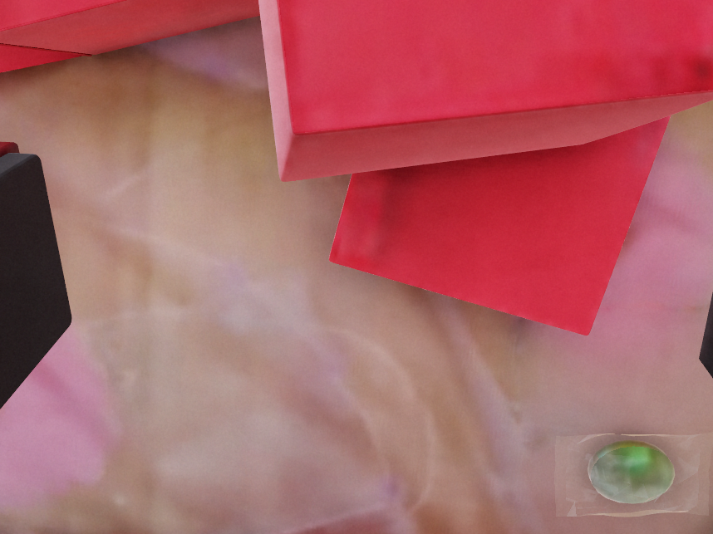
What's the green sweet near (602, 487)'s width?
approx. 1.0 inches
The green sweet near (602, 487): how long?
approx. 2.0 inches
